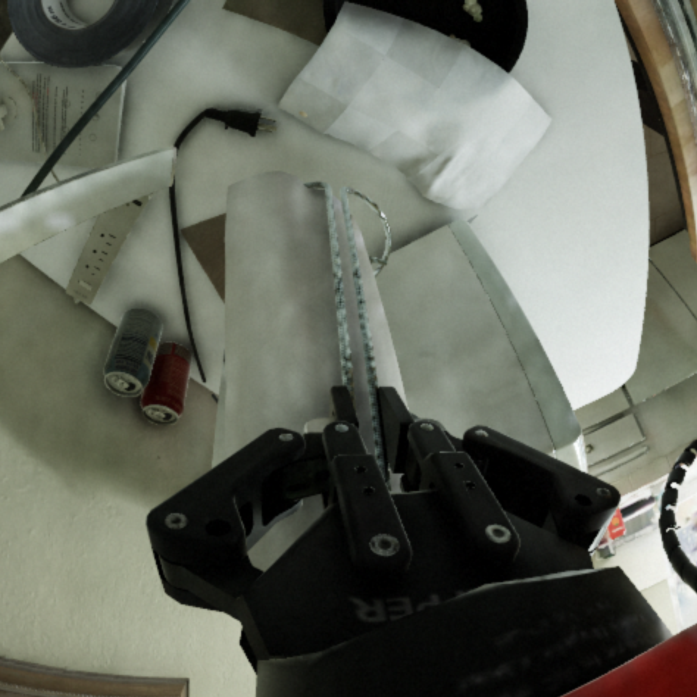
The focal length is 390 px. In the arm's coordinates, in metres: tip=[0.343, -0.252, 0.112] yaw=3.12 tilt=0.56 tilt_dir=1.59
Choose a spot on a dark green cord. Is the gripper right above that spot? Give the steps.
Dark green cord: pixel (109, 90)
Where the gripper would land: (341, 287)
Error right in the picture: about -0.178 m
Error up in the picture: about 0.094 m
Picture right, in the arm's axes = (cos(yaw), sin(yaw)) = (cos(3.12), sin(3.12)) = (-1.000, 0.022)
Picture up, in the arm's axes = (-sin(yaw), cos(yaw)) = (-0.022, -1.000)
Move = error right * picture right + error up * picture up = -0.178 * (-1.000, 0.022) + 0.094 * (-0.022, -1.000) = (0.176, -0.098) m
New position = tip + move = (0.343, -0.252) + (0.176, -0.098) = (0.519, -0.350) m
Distance to move = sqrt(0.176^2 + (-0.098)^2) = 0.201 m
Lined up (within 0.02 m)? 0.201 >= 0.02, so no
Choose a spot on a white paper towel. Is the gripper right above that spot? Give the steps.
White paper towel: pixel (363, 65)
Where the gripper would land: (341, 287)
Error right in the picture: about 0.028 m
Error up in the picture: about 0.106 m
Picture right, in the arm's axes = (cos(yaw), sin(yaw)) = (cos(3.12), sin(3.12)) = (-1.000, 0.022)
Picture up, in the arm's axes = (-sin(yaw), cos(yaw)) = (-0.022, -1.000)
Move = error right * picture right + error up * picture up = 0.028 * (-1.000, 0.022) + 0.106 * (-0.022, -1.000) = (-0.030, -0.105) m
New position = tip + move = (0.343, -0.252) + (-0.030, -0.105) = (0.313, -0.357) m
Distance to move = sqrt((-0.030)^2 + (-0.105)^2) = 0.109 m
Lined up (within 0.02 m)? 0.109 >= 0.02, so no
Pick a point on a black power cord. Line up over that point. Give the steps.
Black power cord: pixel (241, 121)
Where the gripper would land: (341, 287)
Error right in the picture: about -0.077 m
Error up in the picture: about 0.037 m
Picture right, in the arm's axes = (cos(yaw), sin(yaw)) = (cos(3.12), sin(3.12)) = (-1.000, 0.022)
Picture up, in the arm's axes = (-sin(yaw), cos(yaw)) = (-0.022, -1.000)
Move = error right * picture right + error up * picture up = -0.077 * (-1.000, 0.022) + 0.037 * (-0.022, -1.000) = (0.076, -0.039) m
New position = tip + move = (0.343, -0.252) + (0.076, -0.039) = (0.419, -0.291) m
Distance to move = sqrt(0.076^2 + (-0.039)^2) = 0.085 m
Lined up to begin with (within 0.02 m)? 0.085 >= 0.02, so no
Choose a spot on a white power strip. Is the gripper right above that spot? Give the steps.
White power strip: pixel (88, 283)
Where the gripper would land: (341, 287)
Error right in the picture: about -0.290 m
Error up in the picture: about -0.154 m
Picture right, in the arm's axes = (cos(yaw), sin(yaw)) = (cos(3.12), sin(3.12)) = (-1.000, 0.022)
Picture up, in the arm's axes = (-sin(yaw), cos(yaw)) = (-0.022, -1.000)
Move = error right * picture right + error up * picture up = -0.290 * (-1.000, 0.022) + (-0.154) * (-0.022, -1.000) = (0.293, 0.148) m
New position = tip + move = (0.343, -0.252) + (0.293, 0.148) = (0.636, -0.104) m
Distance to move = sqrt(0.293^2 + 0.148^2) = 0.328 m
Lined up (within 0.02 m)? 0.328 >= 0.02, so no
